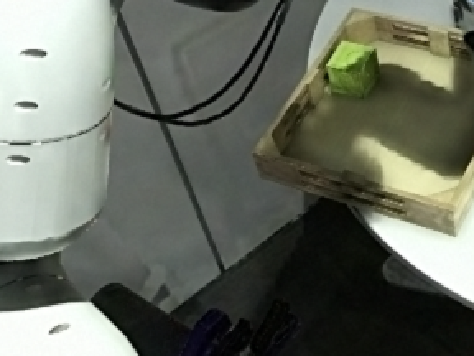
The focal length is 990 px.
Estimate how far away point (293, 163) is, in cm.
126.4
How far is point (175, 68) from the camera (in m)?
1.755
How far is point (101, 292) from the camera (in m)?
1.180
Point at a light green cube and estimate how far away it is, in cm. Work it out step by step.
Position in the image: (357, 65)
Edges: (347, 95), (358, 44)
Size in the image = sqrt((358 - 347)^2 + (95 - 44)^2) = 52 px
True size ≈ 7.3 cm
Depth = focal length * true size / size in the image = 990 * 7.3 / 52 = 139.0 cm
